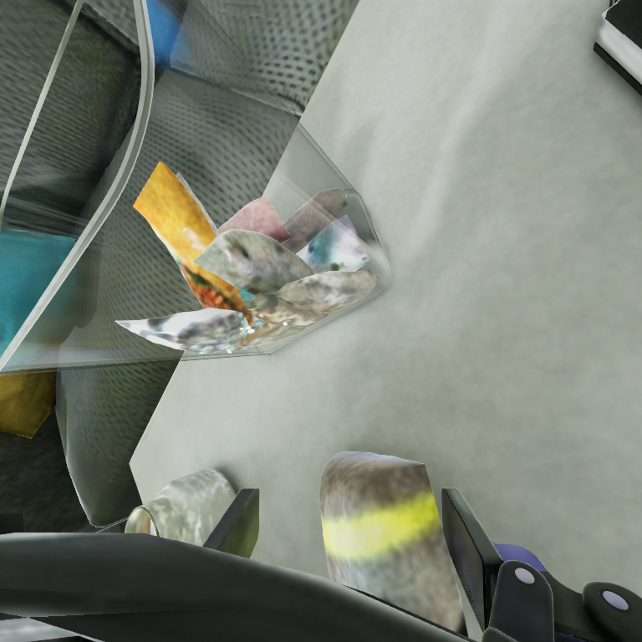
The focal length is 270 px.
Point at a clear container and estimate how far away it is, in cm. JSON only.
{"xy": [133, 124], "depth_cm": 13.1}
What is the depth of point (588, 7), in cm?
14.3
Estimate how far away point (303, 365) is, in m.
0.22
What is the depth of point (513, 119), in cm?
15.6
